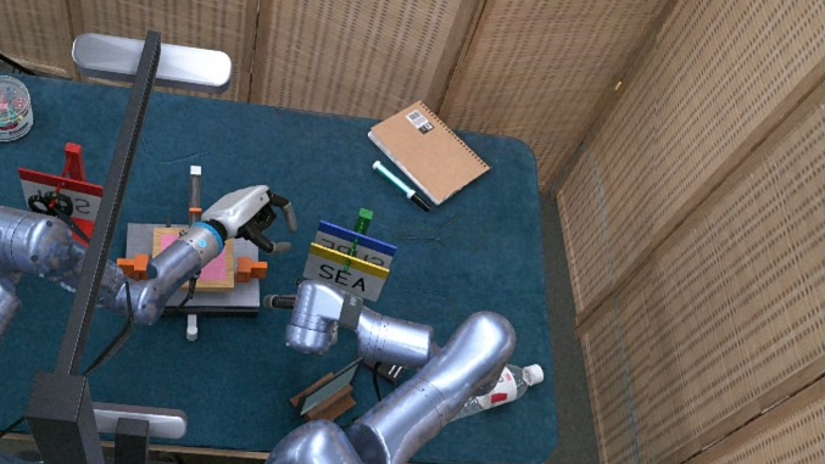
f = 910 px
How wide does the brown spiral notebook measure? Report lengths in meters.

0.21m.

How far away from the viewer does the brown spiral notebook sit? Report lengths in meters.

1.83m.

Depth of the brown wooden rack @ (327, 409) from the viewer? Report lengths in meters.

1.52m.

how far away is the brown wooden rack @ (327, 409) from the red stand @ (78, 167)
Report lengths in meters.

0.57m.

